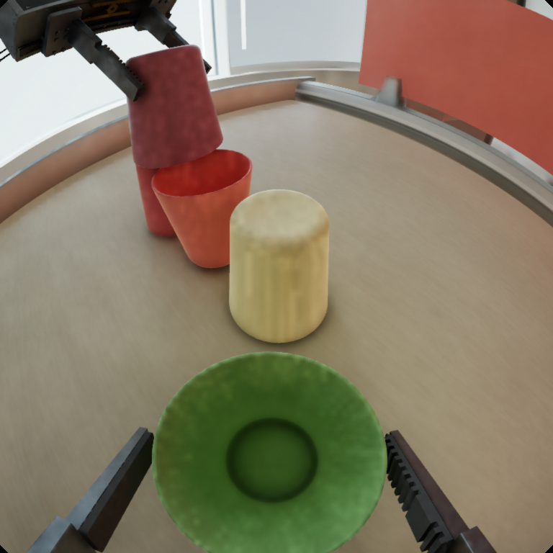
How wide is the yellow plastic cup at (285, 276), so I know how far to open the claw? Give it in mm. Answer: around 58 mm
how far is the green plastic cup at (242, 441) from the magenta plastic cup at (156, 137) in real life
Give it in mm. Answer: around 202 mm
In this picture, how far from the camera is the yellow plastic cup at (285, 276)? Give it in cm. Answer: around 14.0 cm
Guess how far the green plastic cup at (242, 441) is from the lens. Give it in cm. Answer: around 13.7 cm
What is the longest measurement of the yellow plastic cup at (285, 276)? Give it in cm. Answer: around 10.0 cm
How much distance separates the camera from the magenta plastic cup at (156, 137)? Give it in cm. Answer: around 15.1 cm
